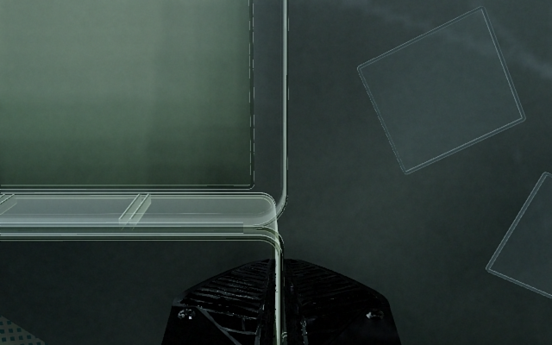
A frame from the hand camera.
The camera sees the clear short divider at (416, 87) at a depth of 215 mm.
As the crow flies, the spot at (308, 17) to the spot at (335, 148) is 52 mm.
The nearer to the camera, of the spot at (367, 282) and the spot at (308, 17), is the spot at (308, 17).
From the viewpoint of this photo, the spot at (485, 165) is 226 mm away.
Along the camera's viewing axis, the spot at (335, 148) is 224 mm out.
The distance from the camera to the spot at (490, 5) is 208 mm.
The spot at (389, 200) lies at roughly 230 mm from the camera.
